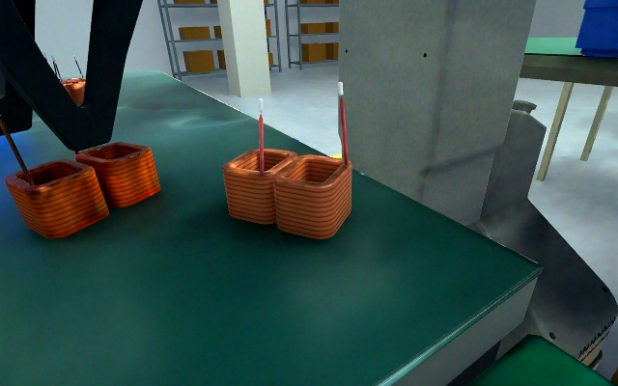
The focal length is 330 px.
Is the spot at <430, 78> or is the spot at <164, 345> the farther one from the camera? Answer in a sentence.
Of the spot at <430, 78> and the spot at <164, 345>, the more distant from the viewpoint is the spot at <430, 78>.

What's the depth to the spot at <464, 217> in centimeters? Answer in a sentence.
The distance between the lens and the spot at <464, 217> is 49.4 cm.

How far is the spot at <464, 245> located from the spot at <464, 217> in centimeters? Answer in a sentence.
The straight-line distance between the spot at <464, 245> and the spot at <464, 217> is 41.3 cm.

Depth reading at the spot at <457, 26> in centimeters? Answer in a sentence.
By my estimate, the spot at <457, 26> is 33.0 cm from the camera.

